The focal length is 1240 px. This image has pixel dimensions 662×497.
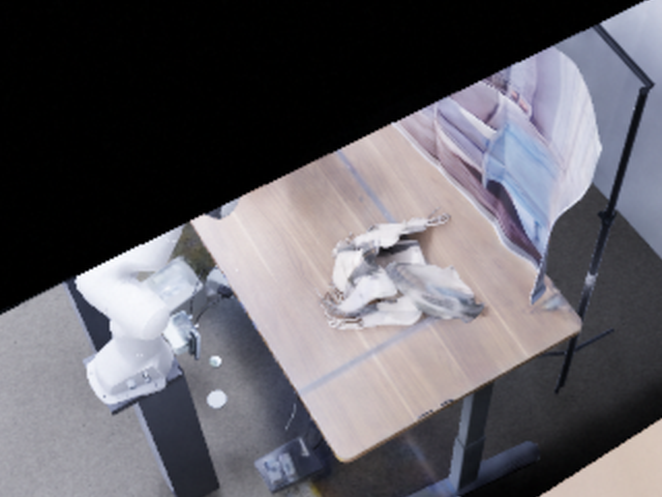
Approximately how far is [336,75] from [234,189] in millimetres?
211

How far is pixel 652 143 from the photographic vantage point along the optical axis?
160.15 inches

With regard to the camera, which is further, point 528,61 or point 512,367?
point 512,367

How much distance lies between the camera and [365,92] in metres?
1.648

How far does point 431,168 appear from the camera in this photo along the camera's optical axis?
3.514 meters

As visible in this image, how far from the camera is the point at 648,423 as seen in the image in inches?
158.20

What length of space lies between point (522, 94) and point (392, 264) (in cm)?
63.6

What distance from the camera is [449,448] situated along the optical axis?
3.996m

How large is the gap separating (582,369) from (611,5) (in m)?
2.545

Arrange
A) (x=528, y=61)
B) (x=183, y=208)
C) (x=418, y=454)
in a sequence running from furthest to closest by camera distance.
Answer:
1. (x=418, y=454)
2. (x=528, y=61)
3. (x=183, y=208)

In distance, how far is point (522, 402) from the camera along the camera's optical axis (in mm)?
4071

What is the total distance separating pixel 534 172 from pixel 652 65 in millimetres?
1107

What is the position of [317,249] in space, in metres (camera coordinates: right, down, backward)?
(-0.037, 0.003, -3.387)

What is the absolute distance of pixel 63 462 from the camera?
401.3 centimetres

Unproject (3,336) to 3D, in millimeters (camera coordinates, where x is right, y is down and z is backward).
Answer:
(-1128, 303, -4261)

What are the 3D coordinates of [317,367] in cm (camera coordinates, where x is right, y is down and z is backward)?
(-3.5, 30.9, -320.2)

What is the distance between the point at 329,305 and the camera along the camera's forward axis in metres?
3.290

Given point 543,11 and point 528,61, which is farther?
point 528,61

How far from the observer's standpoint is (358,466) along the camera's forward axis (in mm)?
3972

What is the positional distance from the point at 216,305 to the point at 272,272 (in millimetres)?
982

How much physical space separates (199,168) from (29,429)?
2.711 meters

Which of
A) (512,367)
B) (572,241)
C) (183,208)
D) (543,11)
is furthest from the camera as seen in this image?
(572,241)

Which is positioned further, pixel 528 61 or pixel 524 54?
pixel 528 61
